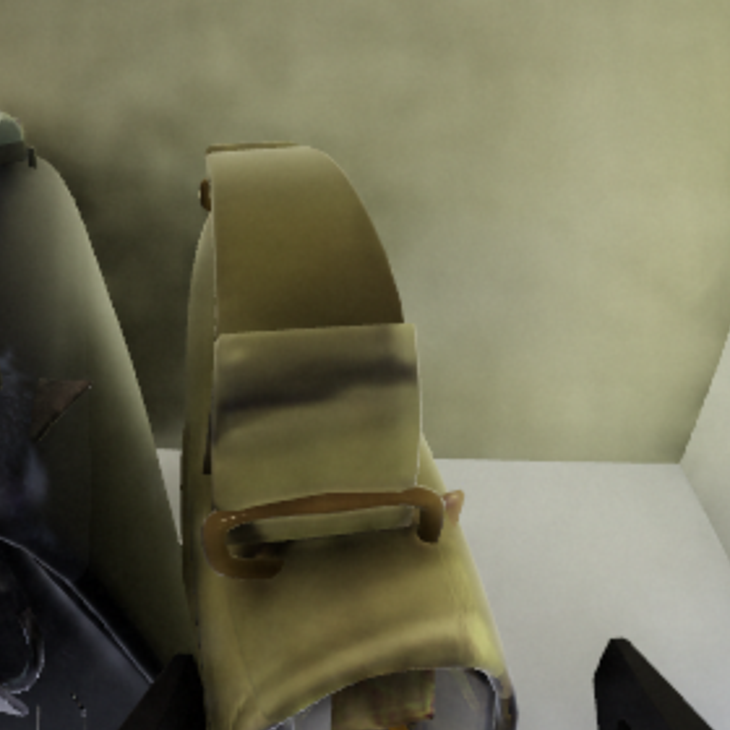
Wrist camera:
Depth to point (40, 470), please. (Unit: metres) 0.094m
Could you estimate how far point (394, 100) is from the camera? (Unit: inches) 9.8in
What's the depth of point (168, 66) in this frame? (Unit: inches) 9.4in
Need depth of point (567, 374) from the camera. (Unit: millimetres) 314mm
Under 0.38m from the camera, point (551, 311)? yes
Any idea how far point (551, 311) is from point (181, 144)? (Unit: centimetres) 17.8cm
